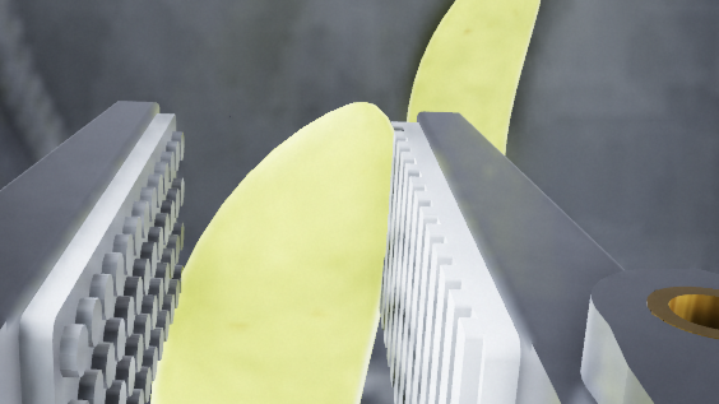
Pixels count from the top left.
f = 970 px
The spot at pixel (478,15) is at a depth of 8 in.
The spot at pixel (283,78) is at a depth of 9 in.
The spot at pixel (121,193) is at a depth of 3 in.
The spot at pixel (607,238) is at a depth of 9 in.
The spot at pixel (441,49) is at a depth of 9 in.
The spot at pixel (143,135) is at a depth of 4 in.
